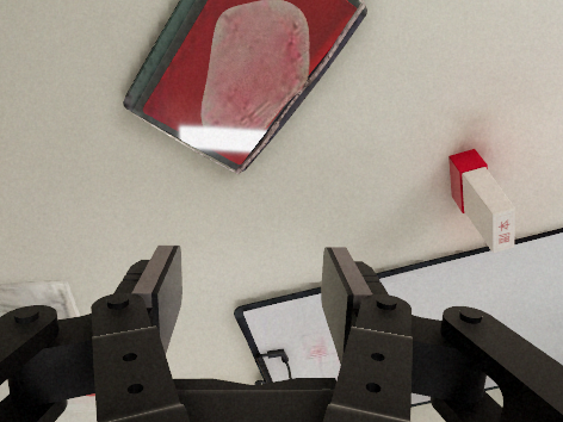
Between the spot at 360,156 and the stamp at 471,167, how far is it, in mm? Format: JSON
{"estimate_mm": 71}
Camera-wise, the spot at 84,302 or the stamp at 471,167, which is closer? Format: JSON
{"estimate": "stamp at 471,167"}
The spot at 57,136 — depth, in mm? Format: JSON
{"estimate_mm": 289}
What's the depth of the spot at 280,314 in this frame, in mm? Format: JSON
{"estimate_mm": 398}
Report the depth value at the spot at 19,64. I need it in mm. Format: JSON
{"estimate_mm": 260}
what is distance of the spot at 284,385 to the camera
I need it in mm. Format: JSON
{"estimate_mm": 88}
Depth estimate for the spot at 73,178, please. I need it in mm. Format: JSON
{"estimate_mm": 308}
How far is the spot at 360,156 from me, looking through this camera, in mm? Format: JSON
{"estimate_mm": 318}
